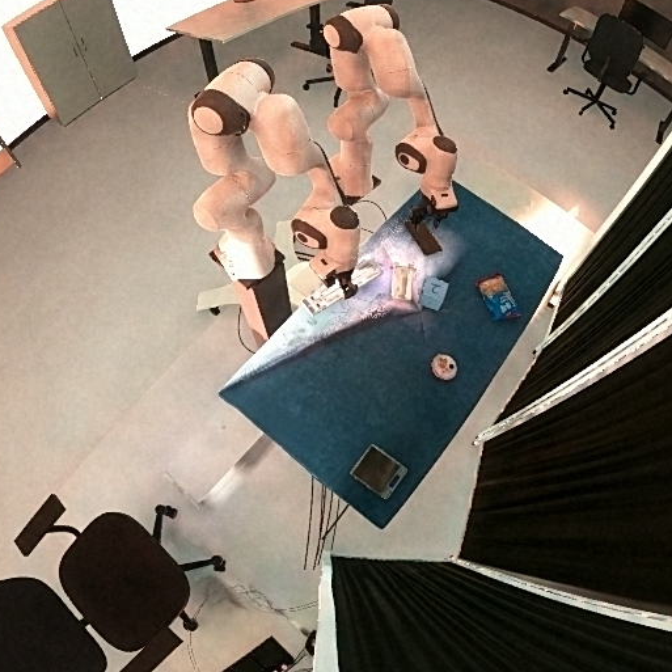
(1) For this image, determine the depth of the digital scale seen at (377,465). (in centimeters)
Solution: 106.3 cm
(2) Compute the depth of the point at (286,402) in camera coordinates. (in centimeters)
Solution: 114.8 cm
(3) Taking 70 cm as the threshold, is the point at (307,167) beyond it from the camera?
Solution: yep
(4) In the actual world, the point at (131,527) is how far from the office chair seen at (34,645), in centimeters?
Solution: 57.6 cm
(5) Distance from the snack bag seen at (497,294) to the digital scale seen at (377,465), in centimeters?
Solution: 67.3 cm
(6) Distance from the point at (503,485) to the phone holder seen at (405,284), in centimeters?
Solution: 81.3 cm
(7) How far does the snack bag seen at (497,294) lie from the point of view of this shot, in centimeters?
Solution: 127.1 cm
